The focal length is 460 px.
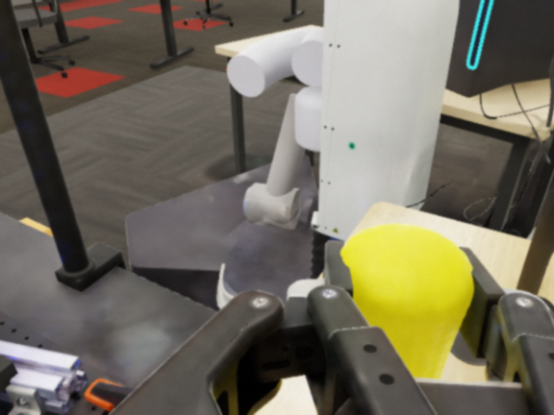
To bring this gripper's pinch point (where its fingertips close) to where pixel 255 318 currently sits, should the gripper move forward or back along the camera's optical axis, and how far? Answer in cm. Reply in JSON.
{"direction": "back", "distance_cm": 5.7}

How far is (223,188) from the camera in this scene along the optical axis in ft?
6.030

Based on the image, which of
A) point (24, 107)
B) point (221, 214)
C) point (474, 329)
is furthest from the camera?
point (221, 214)

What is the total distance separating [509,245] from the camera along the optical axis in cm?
60.8

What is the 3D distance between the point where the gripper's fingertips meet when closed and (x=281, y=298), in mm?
1148

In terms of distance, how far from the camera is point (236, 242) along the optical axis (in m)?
1.532

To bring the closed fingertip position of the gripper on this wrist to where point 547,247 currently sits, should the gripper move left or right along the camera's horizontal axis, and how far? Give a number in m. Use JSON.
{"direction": "right", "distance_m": 0.230}

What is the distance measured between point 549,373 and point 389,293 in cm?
5.0

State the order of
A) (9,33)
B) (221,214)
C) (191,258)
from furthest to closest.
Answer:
1. (221,214)
2. (191,258)
3. (9,33)

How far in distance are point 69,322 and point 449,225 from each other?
54.8 cm

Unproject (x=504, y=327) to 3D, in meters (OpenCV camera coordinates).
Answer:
(0.057, 0.030, 0.112)

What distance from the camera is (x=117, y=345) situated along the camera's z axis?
600mm

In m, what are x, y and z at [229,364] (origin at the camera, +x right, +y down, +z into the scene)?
(-0.010, 0.034, 0.099)

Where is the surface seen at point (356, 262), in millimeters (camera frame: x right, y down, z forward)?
(25, 17, 142)

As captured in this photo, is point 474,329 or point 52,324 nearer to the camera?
point 474,329

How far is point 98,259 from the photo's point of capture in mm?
712

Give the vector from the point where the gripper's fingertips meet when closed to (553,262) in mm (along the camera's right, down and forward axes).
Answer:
(313, 50, 406)

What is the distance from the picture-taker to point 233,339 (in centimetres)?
10.3

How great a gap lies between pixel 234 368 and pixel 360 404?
31mm

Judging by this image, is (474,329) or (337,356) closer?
(337,356)

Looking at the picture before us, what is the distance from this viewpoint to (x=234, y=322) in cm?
11.0

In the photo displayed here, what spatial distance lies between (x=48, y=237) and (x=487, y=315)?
0.804 m

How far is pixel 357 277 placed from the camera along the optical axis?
13.9cm

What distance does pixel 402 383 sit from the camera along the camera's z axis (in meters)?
0.084

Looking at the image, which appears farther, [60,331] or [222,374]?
[60,331]

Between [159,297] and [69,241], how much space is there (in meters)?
0.145

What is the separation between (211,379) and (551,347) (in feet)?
0.234
